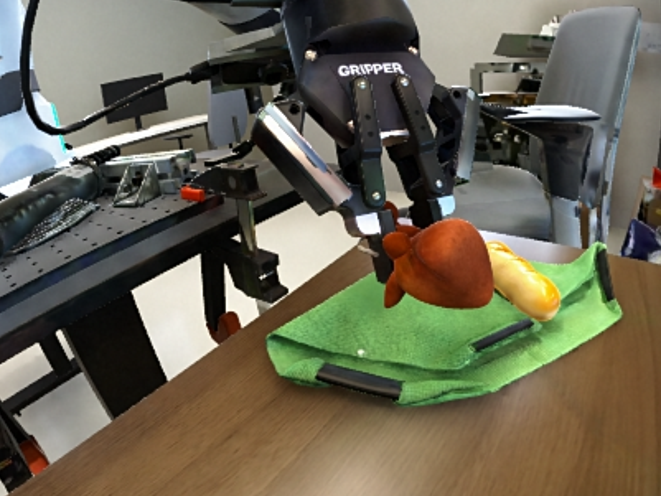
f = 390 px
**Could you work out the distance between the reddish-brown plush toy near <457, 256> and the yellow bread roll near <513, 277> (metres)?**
0.123 metres.

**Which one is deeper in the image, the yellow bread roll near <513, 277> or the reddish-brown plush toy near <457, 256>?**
The yellow bread roll.

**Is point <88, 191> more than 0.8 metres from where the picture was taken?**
No.

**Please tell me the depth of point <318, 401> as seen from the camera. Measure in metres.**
0.212 metres.

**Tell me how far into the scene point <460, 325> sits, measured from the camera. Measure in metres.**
0.241 metres.

